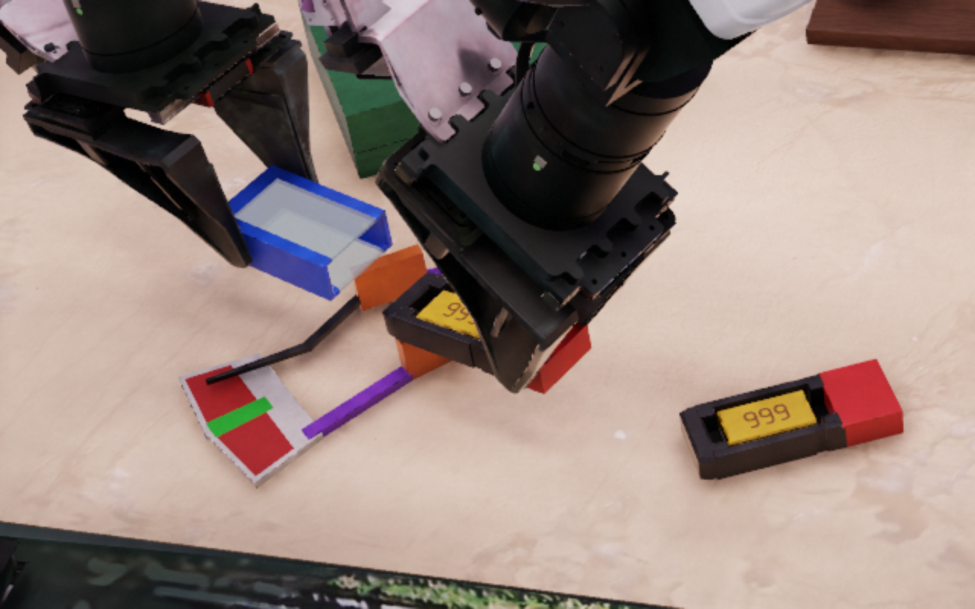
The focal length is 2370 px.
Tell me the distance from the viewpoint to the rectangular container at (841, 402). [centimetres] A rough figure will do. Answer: ~105 cm.
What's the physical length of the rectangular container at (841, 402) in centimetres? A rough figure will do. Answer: ~9 cm.
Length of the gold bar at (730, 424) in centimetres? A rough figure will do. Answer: ~4 cm.
